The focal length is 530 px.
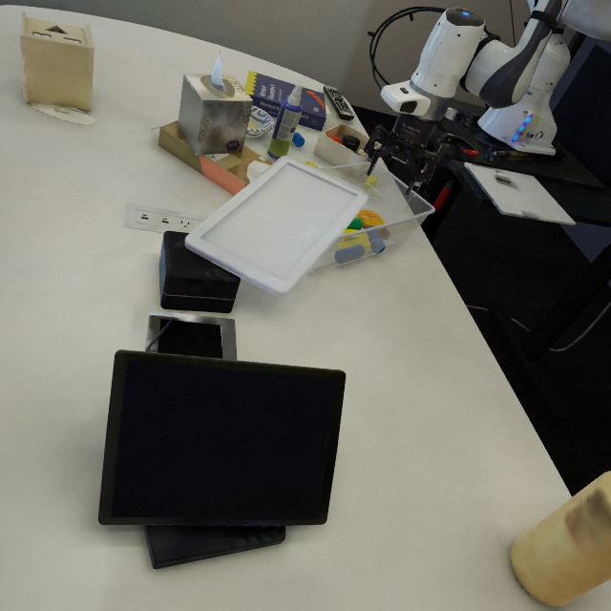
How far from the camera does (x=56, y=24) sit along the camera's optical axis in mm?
1202

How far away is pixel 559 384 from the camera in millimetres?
2279

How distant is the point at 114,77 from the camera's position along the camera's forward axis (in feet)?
4.55

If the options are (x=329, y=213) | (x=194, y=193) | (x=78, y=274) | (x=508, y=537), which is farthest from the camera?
(x=194, y=193)

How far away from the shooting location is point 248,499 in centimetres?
59.7

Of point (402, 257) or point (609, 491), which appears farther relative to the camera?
point (402, 257)

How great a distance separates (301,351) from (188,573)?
0.39m

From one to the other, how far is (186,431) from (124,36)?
57.53 inches

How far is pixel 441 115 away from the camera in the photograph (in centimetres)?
100.6

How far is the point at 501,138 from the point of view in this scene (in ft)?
4.49

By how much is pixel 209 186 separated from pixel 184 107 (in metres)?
0.17

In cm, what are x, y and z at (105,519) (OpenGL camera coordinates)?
(-20.5, -22.0, -54.9)

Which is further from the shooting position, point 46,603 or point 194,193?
point 194,193

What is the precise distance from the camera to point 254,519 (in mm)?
603

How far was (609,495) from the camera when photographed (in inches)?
23.30

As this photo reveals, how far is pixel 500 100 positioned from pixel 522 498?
0.69 metres

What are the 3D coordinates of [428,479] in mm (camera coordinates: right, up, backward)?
(178, -253, -775)
